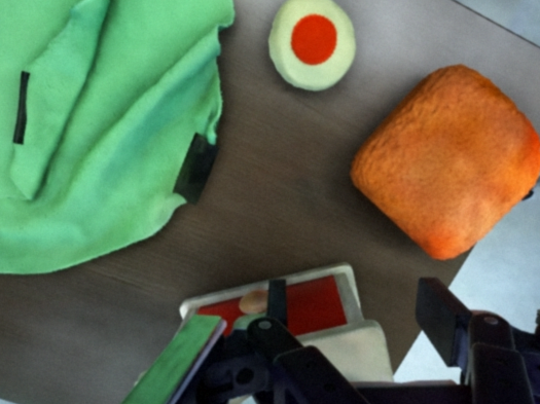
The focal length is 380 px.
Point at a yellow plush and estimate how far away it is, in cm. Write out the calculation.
Pixel: (320, 50)
Edges: (273, 22), (352, 62)
Size in the image = sqrt((352 - 273)^2 + (62 - 22)^2) = 89 px
True size ≈ 5.6 cm
Distance from the camera = focal length * true size / size in the image = 380 * 5.6 / 89 = 23.9 cm
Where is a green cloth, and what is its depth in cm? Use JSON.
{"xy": [29, 152], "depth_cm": 26.5}
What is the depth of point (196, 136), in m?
0.273
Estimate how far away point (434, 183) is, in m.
0.237
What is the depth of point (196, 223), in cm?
29.9
